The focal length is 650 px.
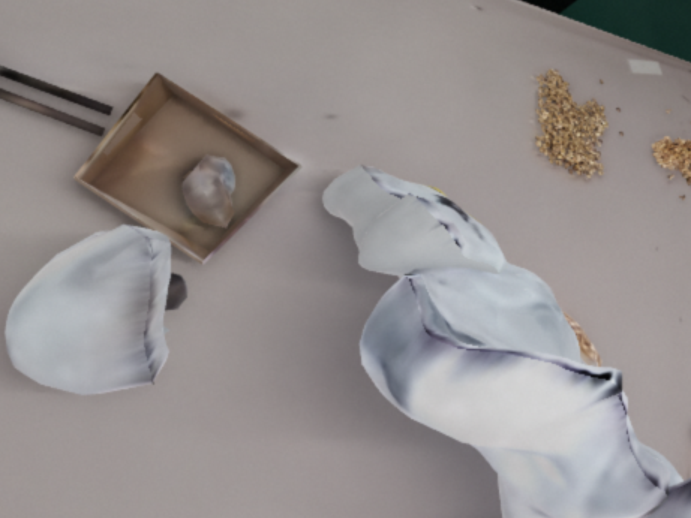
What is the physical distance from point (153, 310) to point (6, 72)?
0.313m

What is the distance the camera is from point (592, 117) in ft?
3.128

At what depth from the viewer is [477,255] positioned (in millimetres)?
622

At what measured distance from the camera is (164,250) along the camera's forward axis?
452mm

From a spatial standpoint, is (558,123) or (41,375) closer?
(41,375)

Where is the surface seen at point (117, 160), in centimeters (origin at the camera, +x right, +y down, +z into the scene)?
(-22.7, -9.9, 62.8)

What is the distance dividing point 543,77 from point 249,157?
1.570ft

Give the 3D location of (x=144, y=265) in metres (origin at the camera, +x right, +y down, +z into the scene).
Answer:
(-0.141, 0.004, 0.447)

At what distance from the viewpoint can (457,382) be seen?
47.3cm

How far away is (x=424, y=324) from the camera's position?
50.7 cm

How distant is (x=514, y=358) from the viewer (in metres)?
0.467

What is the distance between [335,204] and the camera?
675 millimetres

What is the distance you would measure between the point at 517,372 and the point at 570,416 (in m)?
0.051

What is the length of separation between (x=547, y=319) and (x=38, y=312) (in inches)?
17.96

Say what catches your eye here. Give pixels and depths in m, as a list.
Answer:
- crumpled translucent bag (200, 195): 0.616 m
- large white plastic bag (552, 415): 0.461 m

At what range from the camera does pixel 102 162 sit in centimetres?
61.5

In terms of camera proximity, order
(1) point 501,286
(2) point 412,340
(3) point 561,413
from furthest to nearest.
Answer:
(1) point 501,286
(2) point 412,340
(3) point 561,413
